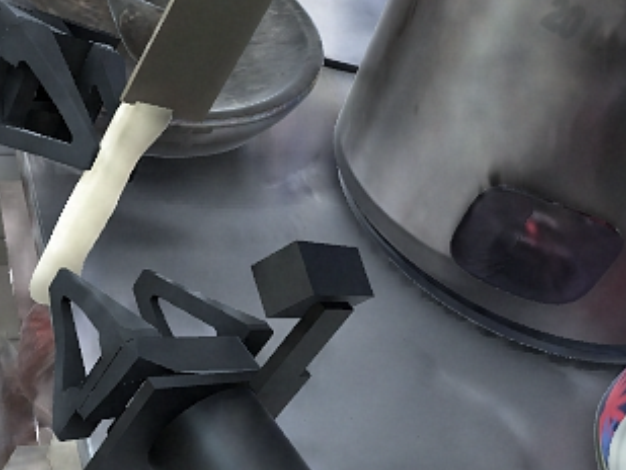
Prompt: Tell me the distance from the viewpoint to point 278,187.
Response: 78.5 cm

Prompt: Are the camera and point 535,398 separated by more than 50 cm?
Response: yep

Prompt: Looking at this photo, what's the depth of point 353,260?
Response: 32.9 cm

Prompt: what is distance of point 187,86 to the camera
Response: 39.5 cm

Prompt: Which sits closer to the camera, point 475,317 or point 361,296, in this frame?
Response: point 361,296

Prompt: Would point 612,345 be more than 150 cm from the camera in this shot?
Response: nope

